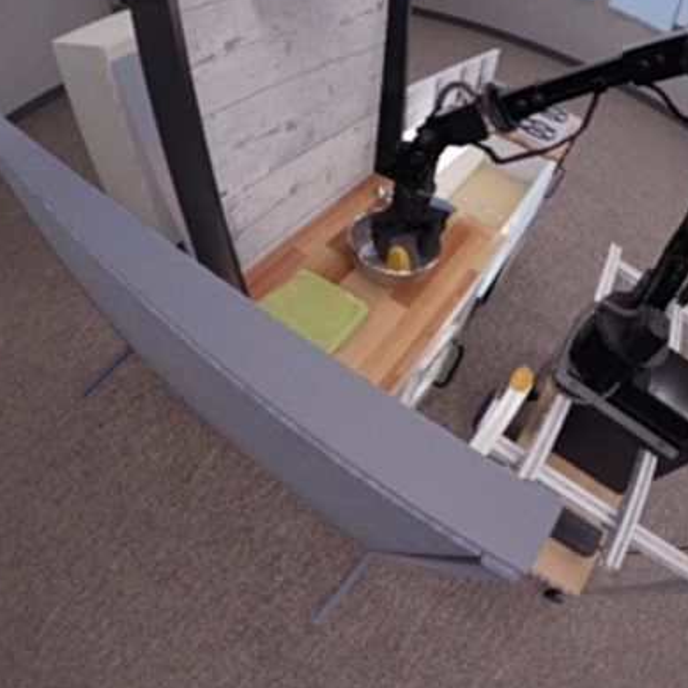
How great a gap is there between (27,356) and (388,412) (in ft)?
4.33

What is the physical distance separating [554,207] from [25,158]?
66.93 inches

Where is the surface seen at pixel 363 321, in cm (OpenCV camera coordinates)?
(2.3, -2.7, 47.7)

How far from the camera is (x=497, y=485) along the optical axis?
139mm

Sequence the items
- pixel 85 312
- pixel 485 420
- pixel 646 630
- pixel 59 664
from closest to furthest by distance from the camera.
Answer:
pixel 485 420
pixel 59 664
pixel 646 630
pixel 85 312

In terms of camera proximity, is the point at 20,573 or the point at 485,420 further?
the point at 20,573

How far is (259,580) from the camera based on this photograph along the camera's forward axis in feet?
2.49

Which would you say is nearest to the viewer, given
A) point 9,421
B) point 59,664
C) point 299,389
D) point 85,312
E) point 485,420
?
point 299,389

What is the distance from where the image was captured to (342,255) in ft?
1.74

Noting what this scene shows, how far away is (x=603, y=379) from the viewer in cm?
38.9

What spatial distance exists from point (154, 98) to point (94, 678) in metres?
1.11

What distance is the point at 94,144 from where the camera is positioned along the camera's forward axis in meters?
1.02

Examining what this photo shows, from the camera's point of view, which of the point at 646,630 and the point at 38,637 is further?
the point at 646,630

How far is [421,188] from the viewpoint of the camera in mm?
383

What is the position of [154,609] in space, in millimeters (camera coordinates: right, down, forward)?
(-410, 595, 699)

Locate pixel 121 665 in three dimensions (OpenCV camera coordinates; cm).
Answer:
(-48.7, 73.4, 61.2)

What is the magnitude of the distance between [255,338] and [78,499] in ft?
3.19

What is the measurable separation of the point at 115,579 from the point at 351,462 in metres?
0.93

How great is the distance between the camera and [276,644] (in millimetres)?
686

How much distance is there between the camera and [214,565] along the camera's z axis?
0.77 metres

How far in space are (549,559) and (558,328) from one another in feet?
2.38

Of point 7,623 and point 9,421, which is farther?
point 9,421

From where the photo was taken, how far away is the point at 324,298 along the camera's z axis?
1.579 feet
